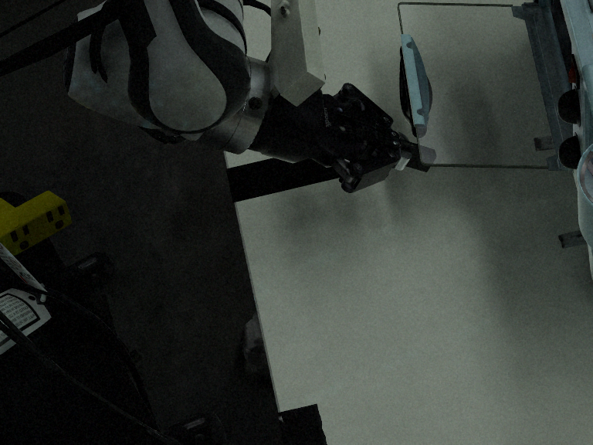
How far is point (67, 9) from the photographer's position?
10.994ft

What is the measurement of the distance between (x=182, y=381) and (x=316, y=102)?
1.069m

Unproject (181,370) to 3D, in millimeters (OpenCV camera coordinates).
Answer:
(-165, 212, 2700)

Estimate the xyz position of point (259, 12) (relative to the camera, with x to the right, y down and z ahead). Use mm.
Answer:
(-40, -226, 2025)

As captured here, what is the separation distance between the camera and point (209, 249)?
287.1cm

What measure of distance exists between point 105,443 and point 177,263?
128.0 centimetres

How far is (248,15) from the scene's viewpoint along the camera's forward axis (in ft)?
6.642

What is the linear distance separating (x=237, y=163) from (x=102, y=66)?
28.2cm

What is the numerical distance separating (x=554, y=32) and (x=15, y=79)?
5.031 ft

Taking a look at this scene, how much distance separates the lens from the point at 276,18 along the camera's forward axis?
168.2 centimetres

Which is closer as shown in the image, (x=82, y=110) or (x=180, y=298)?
(x=180, y=298)

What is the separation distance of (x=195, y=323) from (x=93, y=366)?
109.8cm

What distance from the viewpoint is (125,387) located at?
1.644 m

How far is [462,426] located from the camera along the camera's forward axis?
62.39 inches

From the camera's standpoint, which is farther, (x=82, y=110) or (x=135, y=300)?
(x=82, y=110)

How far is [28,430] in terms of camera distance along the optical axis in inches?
63.09

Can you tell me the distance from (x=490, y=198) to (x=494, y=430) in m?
0.283

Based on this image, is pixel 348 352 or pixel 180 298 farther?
pixel 180 298

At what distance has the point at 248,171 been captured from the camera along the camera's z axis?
1845 mm

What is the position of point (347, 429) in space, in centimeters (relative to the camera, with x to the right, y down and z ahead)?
(4.3, 17.5, 159.7)

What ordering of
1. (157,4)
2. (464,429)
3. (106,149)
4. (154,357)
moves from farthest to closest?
(106,149)
(154,357)
(464,429)
(157,4)

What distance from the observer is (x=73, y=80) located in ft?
5.302

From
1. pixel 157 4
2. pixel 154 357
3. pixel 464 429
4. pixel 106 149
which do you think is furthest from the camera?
pixel 106 149
